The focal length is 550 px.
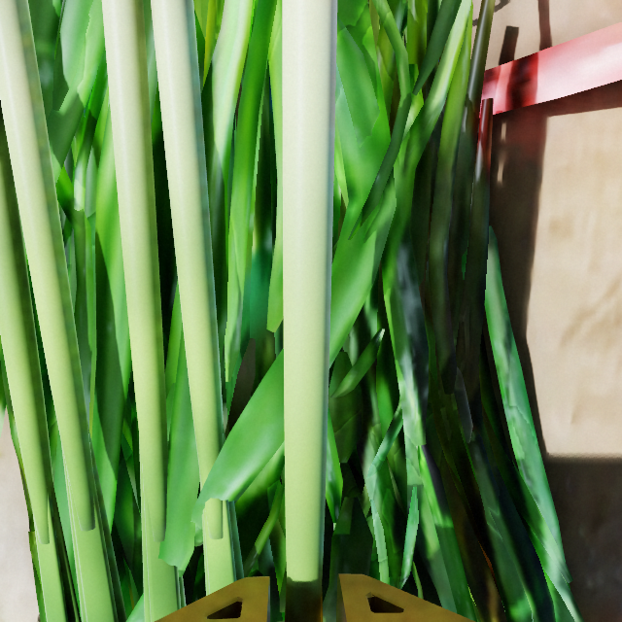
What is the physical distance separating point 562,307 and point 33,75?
13.8 centimetres

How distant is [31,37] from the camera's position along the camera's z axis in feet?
0.334

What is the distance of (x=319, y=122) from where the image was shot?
70mm

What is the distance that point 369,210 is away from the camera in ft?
0.304

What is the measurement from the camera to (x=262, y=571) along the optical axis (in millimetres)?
157

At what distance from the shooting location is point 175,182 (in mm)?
99

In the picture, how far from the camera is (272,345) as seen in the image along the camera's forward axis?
0.142 metres

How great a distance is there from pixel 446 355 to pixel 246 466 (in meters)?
0.048

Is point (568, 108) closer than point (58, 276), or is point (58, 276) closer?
point (58, 276)

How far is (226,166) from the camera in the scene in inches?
4.10

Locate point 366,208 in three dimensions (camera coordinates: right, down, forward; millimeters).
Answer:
(9, -17, 93)

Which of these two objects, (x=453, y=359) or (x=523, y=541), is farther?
(x=523, y=541)

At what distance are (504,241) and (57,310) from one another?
0.370 feet

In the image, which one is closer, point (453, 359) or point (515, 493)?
point (453, 359)

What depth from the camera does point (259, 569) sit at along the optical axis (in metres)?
0.157

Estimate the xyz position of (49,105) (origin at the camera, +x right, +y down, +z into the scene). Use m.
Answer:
(-0.055, -0.043, 0.117)

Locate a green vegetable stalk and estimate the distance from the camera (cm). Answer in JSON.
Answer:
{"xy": [151, 444], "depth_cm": 11.3}

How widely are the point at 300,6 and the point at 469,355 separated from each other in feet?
0.325
